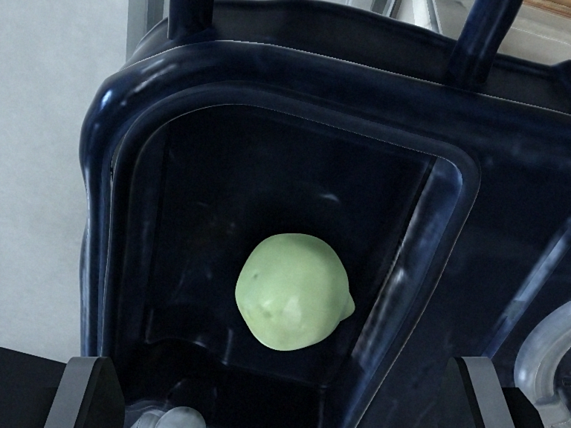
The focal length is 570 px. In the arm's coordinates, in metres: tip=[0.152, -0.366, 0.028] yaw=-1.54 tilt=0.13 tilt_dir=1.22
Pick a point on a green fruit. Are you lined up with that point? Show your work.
Green fruit: at (303, 305)
Where the gripper would land: (312, 180)
Gap right in the picture ≈ 0.000 m
Gap up in the picture ≈ -0.022 m
Picture right, in the arm's axes = (cos(yaw), sin(yaw)) = (cos(-1.54), sin(-1.54)) = (0.031, -1.000)
Picture up, in the arm's axes = (-sin(yaw), cos(yaw)) = (1.000, 0.031)
Move = gap right × picture right + gap up × picture up = 0.000 × (0.031, -1.000) + (-0.022) × (1.000, 0.031) = (-0.022, -0.001) m
Target = tip + move = (0.152, -0.366) + (-0.022, -0.001) = (0.130, -0.367) m
Length of the move = √((-0.022)² + (-0.001)²) = 0.022 m
Lined up (within 0.02 m)? 0.022 ≥ 0.02, so no
